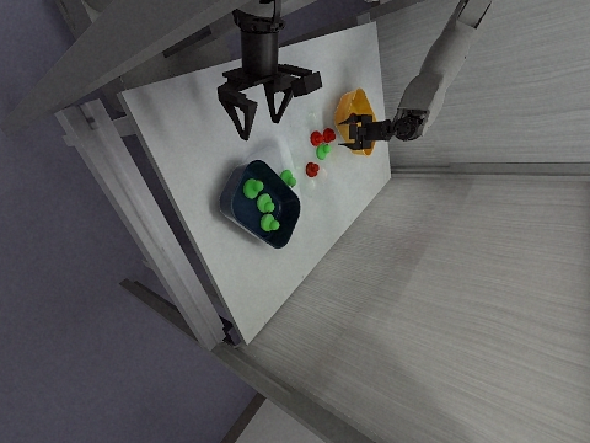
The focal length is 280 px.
Which has the larger distance to the camera, point (57, 287) or the dark blue plastic tray seen at (232, 191)?

point (57, 287)

What's the extra depth of point (167, 385) beyond point (425, 69) (cm)?

61.4

Where along the depth axis is point (94, 246), counting from the camera (cm)?

110.5

Next, the distance between point (284, 435) and point (425, 69). [cm]

205.4

